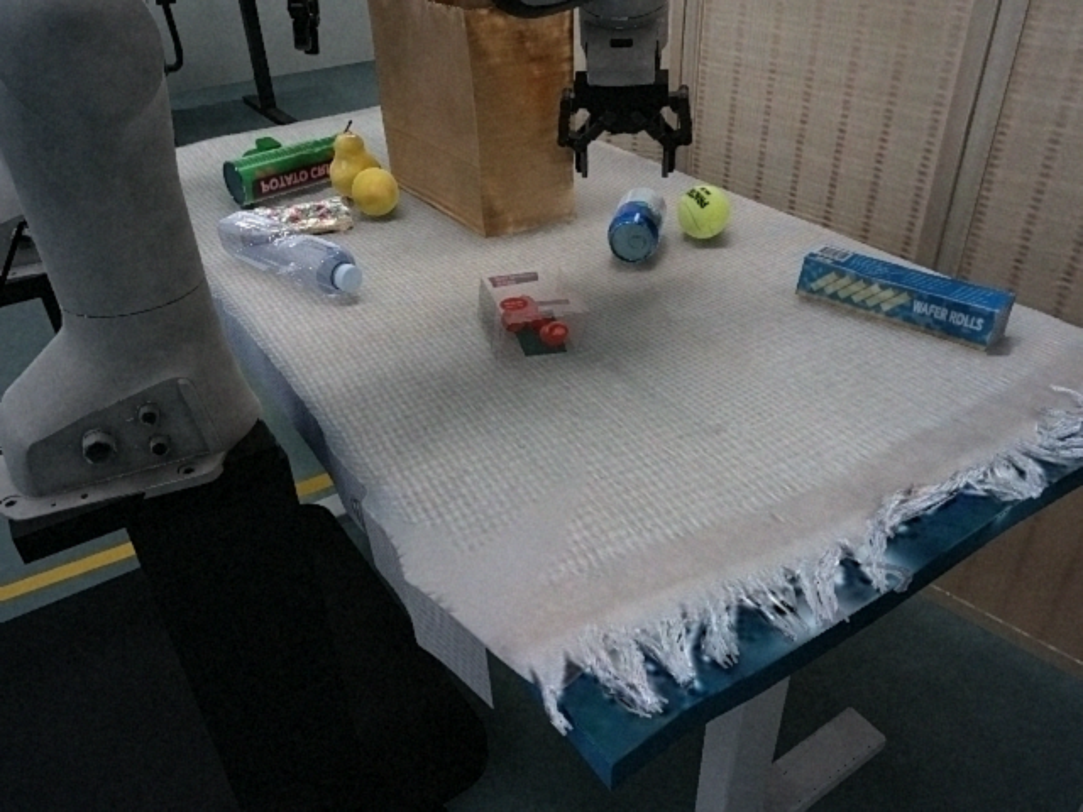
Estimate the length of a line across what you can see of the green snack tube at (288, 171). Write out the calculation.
True size ≈ 6.4 cm
Edge pixels: (282, 147), (293, 190)
Size in pixels = √((293 - 282)² + (190 - 147)²) = 44 px
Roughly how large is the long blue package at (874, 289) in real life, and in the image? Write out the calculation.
True size ≈ 21.2 cm
Edge pixels: (802, 270), (1006, 325)
Size in pixels = √((1006 - 802)² + (325 - 270)²) = 211 px
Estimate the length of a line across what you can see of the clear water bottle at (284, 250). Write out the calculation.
True size ≈ 6.2 cm
Edge pixels: (275, 275), (294, 228)
Size in pixels = √((294 - 275)² + (275 - 228)²) = 51 px
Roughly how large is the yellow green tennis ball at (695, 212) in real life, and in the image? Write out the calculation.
True size ≈ 6.6 cm
Edge pixels: (676, 212), (729, 212)
Size in pixels = 729 - 676 = 53 px
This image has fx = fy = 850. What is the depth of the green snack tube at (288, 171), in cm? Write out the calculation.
Distance from the camera = focal length × true size / size in pixels = 850 × 6.4 / 44 = 123.6 cm
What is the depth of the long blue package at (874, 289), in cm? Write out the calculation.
Distance from the camera = focal length × true size / size in pixels = 850 × 21.2 / 211 = 85.4 cm
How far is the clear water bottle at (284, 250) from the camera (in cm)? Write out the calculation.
Distance from the camera = focal length × true size / size in pixels = 850 × 6.2 / 51 = 103.3 cm
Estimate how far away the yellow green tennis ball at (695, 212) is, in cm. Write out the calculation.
Distance from the camera = focal length × true size / size in pixels = 850 × 6.6 / 53 = 105.8 cm
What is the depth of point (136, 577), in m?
1.427
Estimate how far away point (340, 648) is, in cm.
129.0
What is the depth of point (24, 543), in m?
0.641
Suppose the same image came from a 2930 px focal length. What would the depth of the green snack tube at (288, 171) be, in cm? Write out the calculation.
Distance from the camera = focal length × true size / size in pixels = 2930 × 6.4 / 44 = 426.2 cm
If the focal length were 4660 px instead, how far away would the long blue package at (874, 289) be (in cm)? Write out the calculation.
Distance from the camera = focal length × true size / size in pixels = 4660 × 21.2 / 211 = 468.2 cm
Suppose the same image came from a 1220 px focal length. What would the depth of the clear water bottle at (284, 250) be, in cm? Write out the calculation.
Distance from the camera = focal length × true size / size in pixels = 1220 × 6.2 / 51 = 148.3 cm
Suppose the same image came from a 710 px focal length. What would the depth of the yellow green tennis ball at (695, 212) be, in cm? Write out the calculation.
Distance from the camera = focal length × true size / size in pixels = 710 × 6.6 / 53 = 88.4 cm
